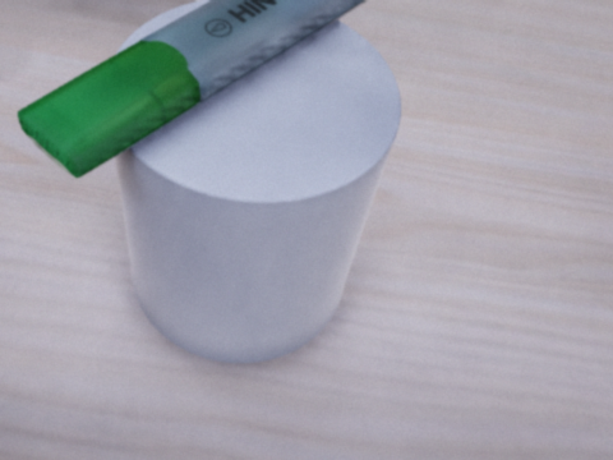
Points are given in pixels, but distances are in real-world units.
How distant is the spot at pixel [51, 254] from the spot at pixel [207, 17]? About 124 millimetres apart.
Find the distance between the spot at pixel [499, 214] and the camera. 291 millimetres or so.
Tell me the distance between the camera and the spot at pixel [58, 414]. Maybe 213 millimetres.
